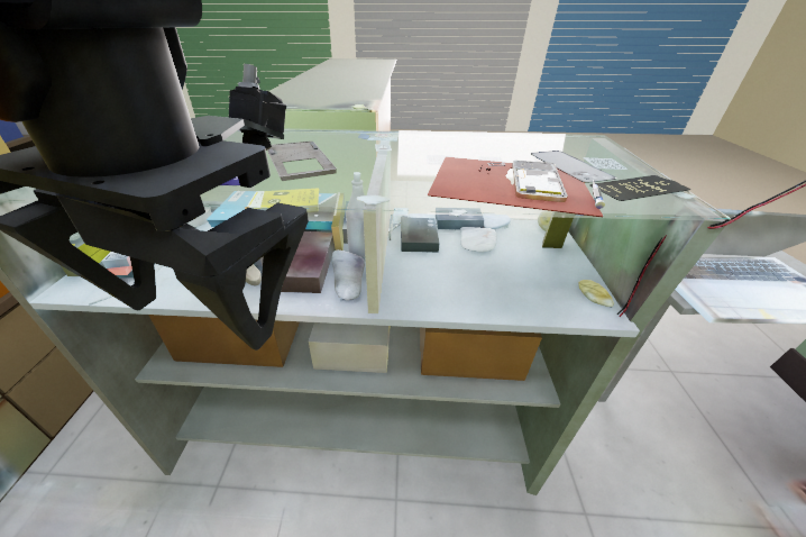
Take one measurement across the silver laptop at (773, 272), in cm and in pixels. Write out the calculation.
True span ≈ 22.9 cm
Edge pixels: (773, 323), (775, 212)
Span in the image = √((775 − 773)² + (323 − 212)²) = 111 px
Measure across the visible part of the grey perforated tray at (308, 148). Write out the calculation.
True span ≈ 10.6 cm
Edge pixels: (272, 163), (325, 156)
Span in the image = √((325 − 272)² + (163 − 156)²) = 53 px
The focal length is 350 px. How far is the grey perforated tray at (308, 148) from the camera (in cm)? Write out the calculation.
Depth = focal length × true span ÷ span in the image = 350 × 10.6 ÷ 53 = 70.0 cm
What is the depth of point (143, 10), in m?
0.115
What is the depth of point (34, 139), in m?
0.128
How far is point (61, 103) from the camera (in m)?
0.117
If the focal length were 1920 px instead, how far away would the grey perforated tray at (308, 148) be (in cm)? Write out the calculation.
Depth = focal length × true span ÷ span in the image = 1920 × 10.6 ÷ 53 = 384.0 cm
